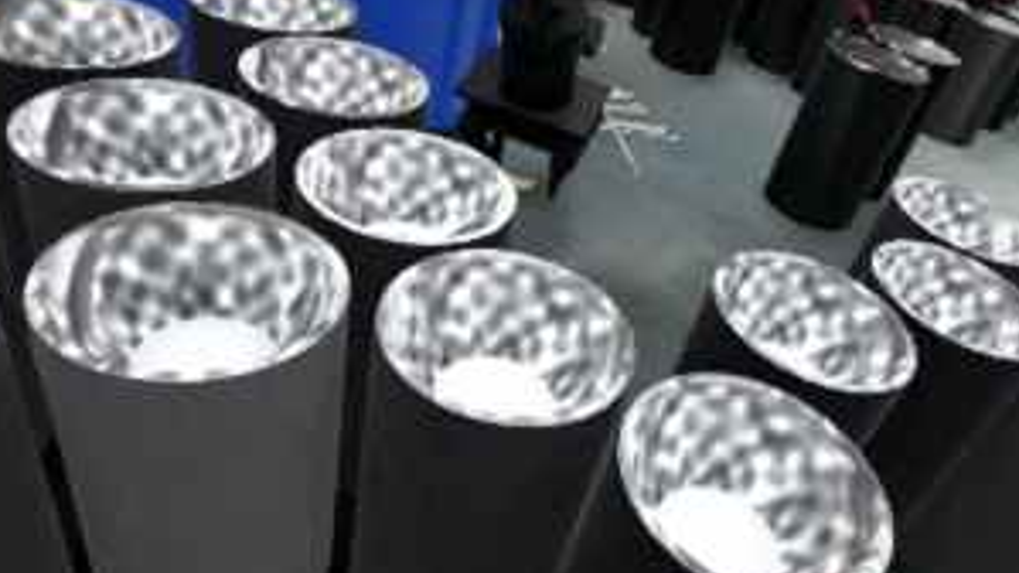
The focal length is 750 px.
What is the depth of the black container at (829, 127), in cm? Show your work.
Physical size ~ 18.1 cm
Edges: (805, 224), (884, 48)
Size in the image = sqrt((884 - 805)**2 + (224 - 48)**2) = 193 px
Distance from the camera = focal length * physical size / size in the image = 750 * 18.1 / 193 = 70.3 cm
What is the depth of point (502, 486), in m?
0.239
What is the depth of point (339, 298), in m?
0.246
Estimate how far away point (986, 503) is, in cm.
37.5
